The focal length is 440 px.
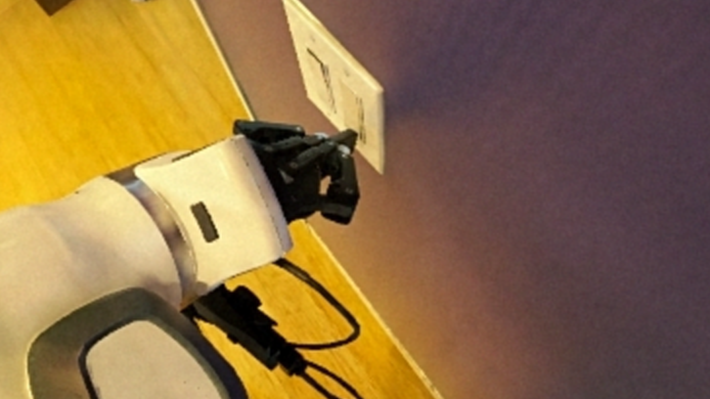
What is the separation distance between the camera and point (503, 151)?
0.254 m

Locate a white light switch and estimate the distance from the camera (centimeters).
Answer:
(337, 63), 37.2 centimeters

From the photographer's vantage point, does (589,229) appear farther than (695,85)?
Yes

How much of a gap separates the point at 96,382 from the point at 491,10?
0.715 feet

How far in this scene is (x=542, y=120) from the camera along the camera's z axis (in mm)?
214

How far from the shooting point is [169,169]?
0.708 ft

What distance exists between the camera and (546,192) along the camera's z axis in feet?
0.790

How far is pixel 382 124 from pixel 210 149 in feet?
0.632

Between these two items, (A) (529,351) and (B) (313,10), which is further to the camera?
(A) (529,351)

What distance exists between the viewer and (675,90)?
0.156 m

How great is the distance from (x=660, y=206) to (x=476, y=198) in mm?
133

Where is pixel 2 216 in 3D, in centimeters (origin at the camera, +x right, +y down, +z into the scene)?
(-16.1, 0.8, 18.1)

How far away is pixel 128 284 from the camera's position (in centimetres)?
19.2

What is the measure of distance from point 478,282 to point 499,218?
0.124 metres

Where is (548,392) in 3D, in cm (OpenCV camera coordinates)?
(18.0, 18.9, 41.3)

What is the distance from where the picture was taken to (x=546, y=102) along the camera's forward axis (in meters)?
0.206

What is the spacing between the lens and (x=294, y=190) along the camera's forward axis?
1.021 feet

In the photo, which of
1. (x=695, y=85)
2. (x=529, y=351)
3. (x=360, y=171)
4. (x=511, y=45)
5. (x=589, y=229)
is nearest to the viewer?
(x=695, y=85)
